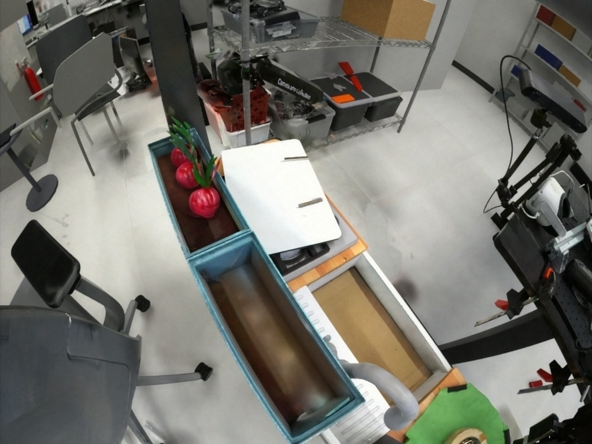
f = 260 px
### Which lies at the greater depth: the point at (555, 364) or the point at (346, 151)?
point at (346, 151)

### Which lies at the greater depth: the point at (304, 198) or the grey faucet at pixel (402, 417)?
point at (304, 198)

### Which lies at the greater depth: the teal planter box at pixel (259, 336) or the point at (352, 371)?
teal planter box at pixel (259, 336)

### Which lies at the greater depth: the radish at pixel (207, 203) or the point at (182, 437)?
point at (182, 437)

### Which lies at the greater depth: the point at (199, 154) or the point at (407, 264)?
point at (407, 264)

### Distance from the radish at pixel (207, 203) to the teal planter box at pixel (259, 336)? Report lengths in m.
0.205

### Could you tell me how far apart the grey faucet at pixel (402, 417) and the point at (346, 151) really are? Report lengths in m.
1.508

